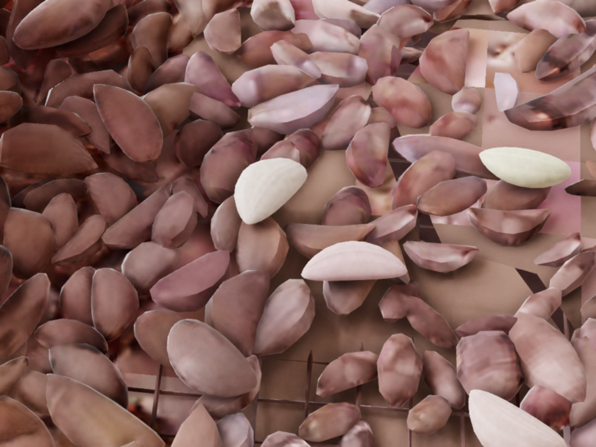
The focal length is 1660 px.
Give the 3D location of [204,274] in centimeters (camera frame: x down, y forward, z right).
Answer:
(1.2, 38.5, -2.2)

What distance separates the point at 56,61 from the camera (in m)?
0.446

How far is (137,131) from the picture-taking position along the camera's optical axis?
408 mm

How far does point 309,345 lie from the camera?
39.0cm

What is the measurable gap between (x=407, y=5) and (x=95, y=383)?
0.492ft

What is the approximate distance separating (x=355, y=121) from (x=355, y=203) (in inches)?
1.18

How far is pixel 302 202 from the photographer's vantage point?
415 mm

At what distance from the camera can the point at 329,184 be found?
420 millimetres

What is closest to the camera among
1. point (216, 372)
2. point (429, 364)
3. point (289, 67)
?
point (216, 372)

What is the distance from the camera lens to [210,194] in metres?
0.412

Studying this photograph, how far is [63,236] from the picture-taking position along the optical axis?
1.302 feet

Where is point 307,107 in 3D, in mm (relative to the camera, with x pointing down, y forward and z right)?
(-30, 430, 2)

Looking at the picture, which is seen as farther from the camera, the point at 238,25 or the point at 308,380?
the point at 238,25

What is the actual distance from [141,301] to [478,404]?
0.088 meters

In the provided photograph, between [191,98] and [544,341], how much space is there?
0.387ft

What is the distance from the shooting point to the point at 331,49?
44.7cm

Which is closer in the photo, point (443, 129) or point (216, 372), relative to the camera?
point (216, 372)
